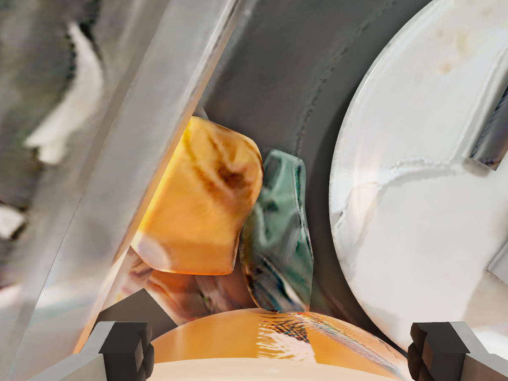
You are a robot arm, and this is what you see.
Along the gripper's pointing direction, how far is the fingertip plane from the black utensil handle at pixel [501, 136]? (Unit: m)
0.159 m.
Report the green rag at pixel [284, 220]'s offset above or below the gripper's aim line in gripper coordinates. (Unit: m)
0.019 m down.
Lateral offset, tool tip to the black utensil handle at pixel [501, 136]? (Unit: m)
0.139 m to the right.
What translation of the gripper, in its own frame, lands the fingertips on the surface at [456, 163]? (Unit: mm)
117 mm to the right; 14 mm up; 165 mm forward.
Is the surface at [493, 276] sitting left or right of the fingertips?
Right.
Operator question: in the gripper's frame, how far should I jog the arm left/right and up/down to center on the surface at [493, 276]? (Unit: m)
0.149 m to the right; 0.061 m down.
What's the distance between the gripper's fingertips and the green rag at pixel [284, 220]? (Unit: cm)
15.3 cm.
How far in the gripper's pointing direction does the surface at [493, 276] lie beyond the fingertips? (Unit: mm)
156 mm.
